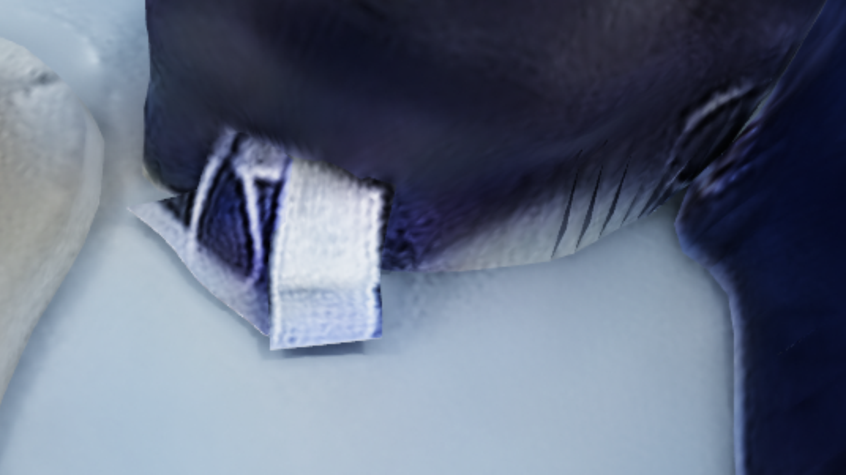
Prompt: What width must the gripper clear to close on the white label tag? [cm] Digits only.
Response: 6.4

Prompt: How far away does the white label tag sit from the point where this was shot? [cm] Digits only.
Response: 36.0

